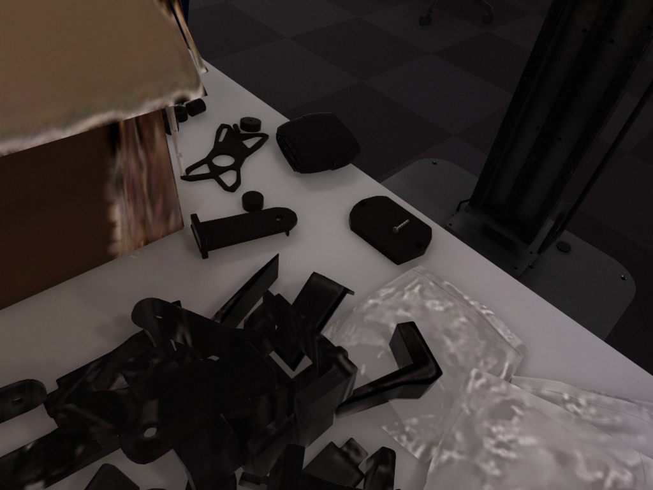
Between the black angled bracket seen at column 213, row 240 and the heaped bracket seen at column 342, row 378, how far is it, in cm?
18.5 centimeters
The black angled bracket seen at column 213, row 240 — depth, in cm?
39.8 centimeters
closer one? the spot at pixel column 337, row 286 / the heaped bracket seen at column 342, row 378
the heaped bracket seen at column 342, row 378
